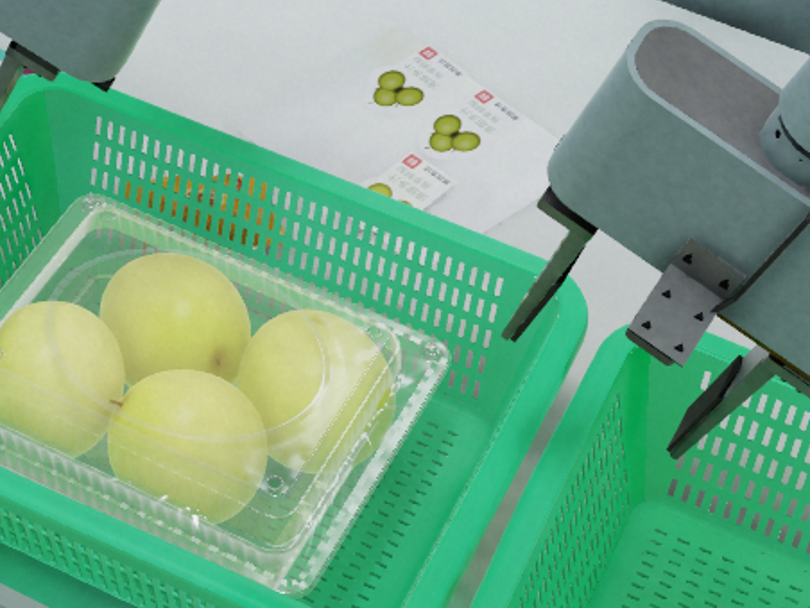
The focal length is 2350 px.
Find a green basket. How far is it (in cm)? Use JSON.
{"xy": [56, 182], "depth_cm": 133.3}
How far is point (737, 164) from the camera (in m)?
0.93
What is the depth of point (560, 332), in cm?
118.8
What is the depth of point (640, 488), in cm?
123.0
